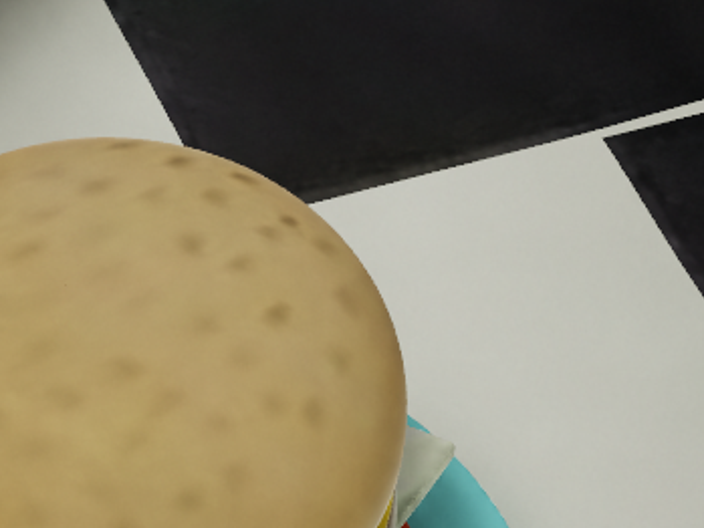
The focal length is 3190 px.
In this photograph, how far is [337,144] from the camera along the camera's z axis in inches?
17.94

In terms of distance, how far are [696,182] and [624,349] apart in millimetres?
35

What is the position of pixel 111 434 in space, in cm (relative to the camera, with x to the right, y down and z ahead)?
(-2.5, 1.8, 32.9)

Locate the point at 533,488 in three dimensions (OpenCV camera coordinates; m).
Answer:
(0.024, 0.029, 0.418)

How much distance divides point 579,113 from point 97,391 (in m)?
0.151

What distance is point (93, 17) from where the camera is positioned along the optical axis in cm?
46.8

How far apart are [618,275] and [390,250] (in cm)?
3.2

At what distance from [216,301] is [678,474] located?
0.103m

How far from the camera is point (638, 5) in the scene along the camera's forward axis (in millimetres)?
483

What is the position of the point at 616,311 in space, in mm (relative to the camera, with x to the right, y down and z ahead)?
(36, 7, 440)

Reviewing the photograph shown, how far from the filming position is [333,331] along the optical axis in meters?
0.343

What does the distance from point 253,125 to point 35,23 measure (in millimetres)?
37

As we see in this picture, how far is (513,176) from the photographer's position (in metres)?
0.456

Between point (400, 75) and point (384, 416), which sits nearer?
point (384, 416)

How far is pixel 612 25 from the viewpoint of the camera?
47.9 centimetres

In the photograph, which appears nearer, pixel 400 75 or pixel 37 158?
pixel 37 158

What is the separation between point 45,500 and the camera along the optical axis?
1.071 feet

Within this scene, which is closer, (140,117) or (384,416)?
(384,416)

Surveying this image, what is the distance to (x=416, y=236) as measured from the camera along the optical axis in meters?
0.446

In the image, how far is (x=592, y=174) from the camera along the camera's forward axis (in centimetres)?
45.8

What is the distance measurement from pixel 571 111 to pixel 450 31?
0.076ft
